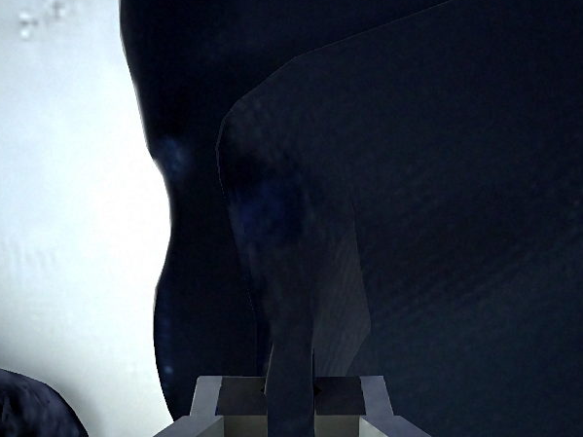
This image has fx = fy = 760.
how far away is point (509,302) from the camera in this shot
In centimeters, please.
approximately 20.4 cm
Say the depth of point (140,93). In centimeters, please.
approximately 21.3 cm
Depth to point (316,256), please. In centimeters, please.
approximately 16.1 cm
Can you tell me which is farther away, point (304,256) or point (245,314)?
point (245,314)
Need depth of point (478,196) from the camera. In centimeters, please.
approximately 19.2 cm
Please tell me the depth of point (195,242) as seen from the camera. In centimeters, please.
approximately 21.3 cm
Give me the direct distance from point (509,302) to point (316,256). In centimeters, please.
approximately 6.9 cm
